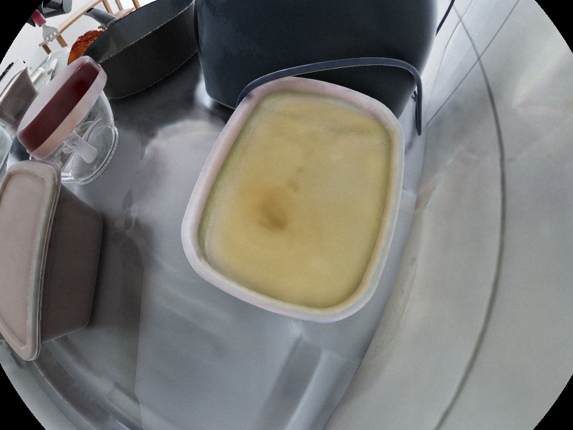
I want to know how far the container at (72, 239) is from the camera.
about 12.2 cm
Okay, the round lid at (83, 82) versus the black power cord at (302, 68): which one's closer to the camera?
the black power cord
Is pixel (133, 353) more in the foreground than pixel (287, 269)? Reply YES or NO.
NO
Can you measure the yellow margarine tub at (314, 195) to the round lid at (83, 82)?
about 22.3 cm
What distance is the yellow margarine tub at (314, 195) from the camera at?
about 10.0 cm
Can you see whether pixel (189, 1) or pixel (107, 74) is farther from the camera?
pixel (189, 1)
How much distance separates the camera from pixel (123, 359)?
about 13.7 cm
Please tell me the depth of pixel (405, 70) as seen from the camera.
about 10.4 cm
